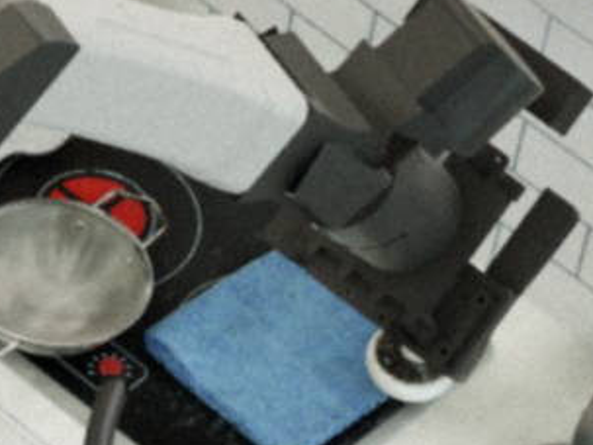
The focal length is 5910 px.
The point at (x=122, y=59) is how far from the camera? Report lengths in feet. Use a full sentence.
The point at (x=122, y=59) is at a depth of 8.2 feet.

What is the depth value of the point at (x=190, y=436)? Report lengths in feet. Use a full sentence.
The image puts the point at (x=190, y=436) at a depth of 9.5 feet.

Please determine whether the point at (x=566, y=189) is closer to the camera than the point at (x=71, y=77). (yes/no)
No.

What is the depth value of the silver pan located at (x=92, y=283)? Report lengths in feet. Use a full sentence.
From the viewpoint of this photo, the silver pan located at (x=92, y=283) is 9.6 feet away.

